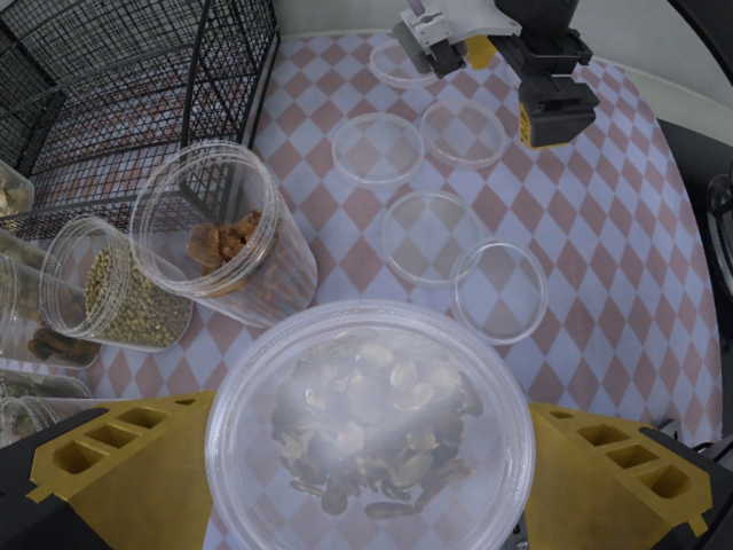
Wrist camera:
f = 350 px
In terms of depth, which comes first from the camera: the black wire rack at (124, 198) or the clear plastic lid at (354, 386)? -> The clear plastic lid
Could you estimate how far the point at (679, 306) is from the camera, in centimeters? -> Roughly 25.7 cm
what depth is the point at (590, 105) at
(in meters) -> Roughly 0.191 m
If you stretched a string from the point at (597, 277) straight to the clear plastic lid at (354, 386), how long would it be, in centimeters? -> Roughly 28.8 cm
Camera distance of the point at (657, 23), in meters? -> Roughly 0.263 m
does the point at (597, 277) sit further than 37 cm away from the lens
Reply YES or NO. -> NO
